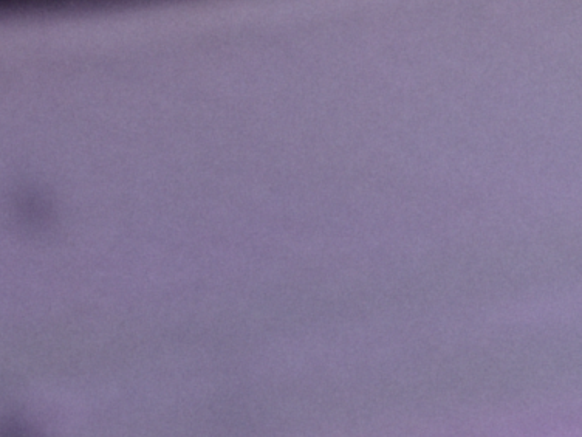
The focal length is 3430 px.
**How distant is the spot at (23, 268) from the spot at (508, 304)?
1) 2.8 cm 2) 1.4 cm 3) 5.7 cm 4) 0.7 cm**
3

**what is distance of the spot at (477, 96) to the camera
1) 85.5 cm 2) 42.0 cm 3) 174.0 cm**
2

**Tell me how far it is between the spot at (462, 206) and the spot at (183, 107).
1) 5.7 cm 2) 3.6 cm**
2

